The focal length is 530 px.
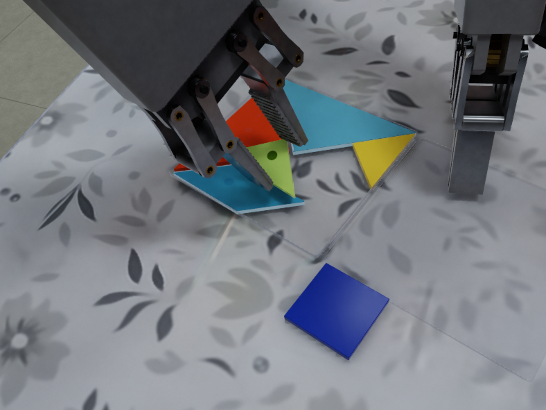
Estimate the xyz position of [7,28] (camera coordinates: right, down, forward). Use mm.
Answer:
(-976, -647, 1970)

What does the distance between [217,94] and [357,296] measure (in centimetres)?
15.5

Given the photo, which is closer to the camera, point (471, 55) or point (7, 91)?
point (471, 55)

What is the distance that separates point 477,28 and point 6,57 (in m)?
1.917

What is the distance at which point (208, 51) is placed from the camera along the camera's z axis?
0.288 metres

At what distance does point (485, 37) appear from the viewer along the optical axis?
300 millimetres

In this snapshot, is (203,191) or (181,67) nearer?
(181,67)

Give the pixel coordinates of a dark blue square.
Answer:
[340, 309]

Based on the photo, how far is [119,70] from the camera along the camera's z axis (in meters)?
0.257

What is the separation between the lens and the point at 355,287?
1.147 feet

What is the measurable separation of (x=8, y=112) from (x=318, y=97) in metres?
1.498

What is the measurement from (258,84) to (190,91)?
0.201 ft

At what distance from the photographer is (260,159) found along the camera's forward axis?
1.294 feet

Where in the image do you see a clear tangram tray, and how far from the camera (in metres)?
(434, 270), 0.357 metres

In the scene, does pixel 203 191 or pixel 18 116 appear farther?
pixel 18 116

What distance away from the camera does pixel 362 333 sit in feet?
1.080

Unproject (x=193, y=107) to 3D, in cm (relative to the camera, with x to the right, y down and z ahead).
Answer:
(-4.5, -5.5, 30.5)

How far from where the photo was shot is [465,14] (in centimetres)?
29.9

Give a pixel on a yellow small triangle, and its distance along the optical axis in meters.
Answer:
(381, 154), 0.418 meters

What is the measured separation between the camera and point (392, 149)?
1.379 ft
